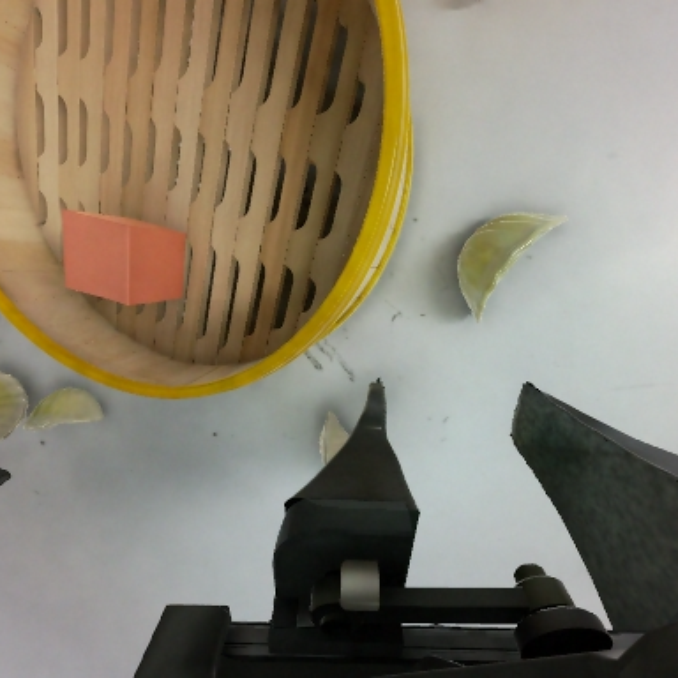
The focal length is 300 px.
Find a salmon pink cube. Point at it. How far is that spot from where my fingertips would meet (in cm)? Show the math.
Where the fingertips would meet: pixel (448, 403), depth: about 12.2 cm
Salmon pink cube: pixel (119, 249), depth: about 12.8 cm
Ahead = object depth - fingertip depth = 12.8 - 12.2 = 0.6 cm
Right of the fingertips: about -13.8 cm
Down from the fingertips: about -6.4 cm
Total distance = sqrt(ahead^2 + right^2 + down^2) = sqrt(0.6^2 + (-13.8)^2 + (-6.4)^2) = 15.2 cm
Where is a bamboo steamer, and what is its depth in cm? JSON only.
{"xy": [101, 117], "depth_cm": 15.2}
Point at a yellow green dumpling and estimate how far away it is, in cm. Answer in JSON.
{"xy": [502, 232], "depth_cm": 13.2}
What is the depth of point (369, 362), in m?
0.18
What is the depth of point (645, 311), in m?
0.15
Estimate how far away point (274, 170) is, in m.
0.14
